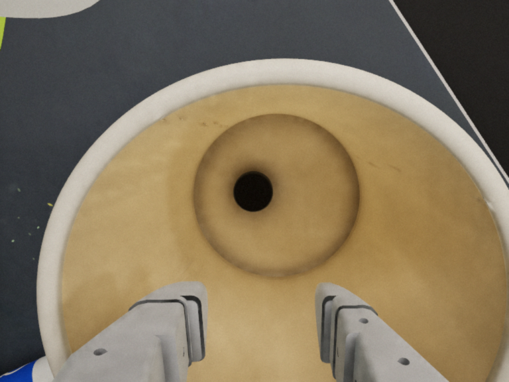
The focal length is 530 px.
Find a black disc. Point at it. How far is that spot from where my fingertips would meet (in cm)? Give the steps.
Where the fingertips would meet: pixel (221, 293), depth ≈ 9.1 cm
Black disc: pixel (246, 190), depth ≈ 17.2 cm
Ahead = object depth - fingertip depth = 17.2 - 9.1 = 8.1 cm
Right of the fingertips ≈ 0.3 cm
Down from the fingertips ≈ -1.8 cm
Total distance = √(ahead² + right² + down²) = √(8.1² + 0.3² + (-1.8)²) = 8.3 cm
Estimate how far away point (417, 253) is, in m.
0.126
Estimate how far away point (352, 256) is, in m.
0.168
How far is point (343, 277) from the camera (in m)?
0.163
